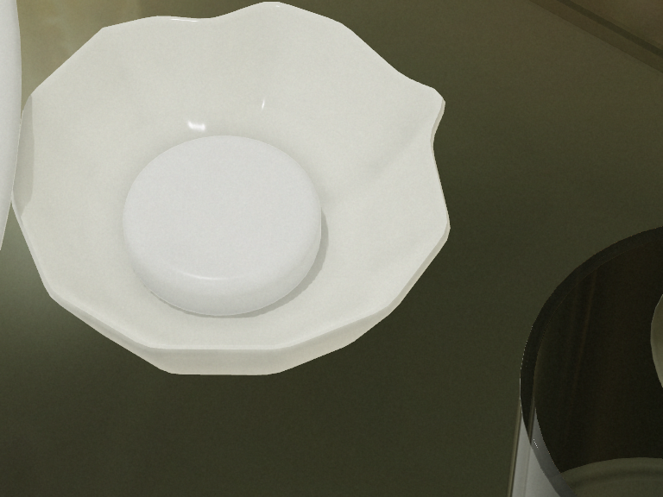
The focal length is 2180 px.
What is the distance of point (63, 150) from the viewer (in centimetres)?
48.7

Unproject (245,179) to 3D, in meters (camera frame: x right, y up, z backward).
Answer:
(-0.019, 0.015, -0.484)

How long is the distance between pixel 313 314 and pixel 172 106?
2.54 inches

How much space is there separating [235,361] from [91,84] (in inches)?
3.24

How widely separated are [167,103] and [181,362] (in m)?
0.08

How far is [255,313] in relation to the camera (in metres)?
0.48

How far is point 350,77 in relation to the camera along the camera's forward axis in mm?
493

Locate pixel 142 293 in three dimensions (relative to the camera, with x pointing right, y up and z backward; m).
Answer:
(-0.042, -0.010, -0.479)

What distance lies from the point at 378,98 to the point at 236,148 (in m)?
0.03

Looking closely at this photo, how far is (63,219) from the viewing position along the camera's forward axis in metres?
0.48

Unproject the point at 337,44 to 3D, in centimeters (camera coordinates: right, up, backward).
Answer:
(0.1, 4.6, -49.4)

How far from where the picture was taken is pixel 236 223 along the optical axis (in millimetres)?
477

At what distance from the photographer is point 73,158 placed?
48.9 cm

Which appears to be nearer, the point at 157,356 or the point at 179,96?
the point at 157,356

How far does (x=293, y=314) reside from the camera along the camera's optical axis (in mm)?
475

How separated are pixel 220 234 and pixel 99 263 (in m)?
0.03

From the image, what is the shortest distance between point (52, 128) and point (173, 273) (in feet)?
0.15

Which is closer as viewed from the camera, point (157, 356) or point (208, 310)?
point (157, 356)

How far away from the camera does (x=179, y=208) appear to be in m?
0.48

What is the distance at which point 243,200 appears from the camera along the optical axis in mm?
480
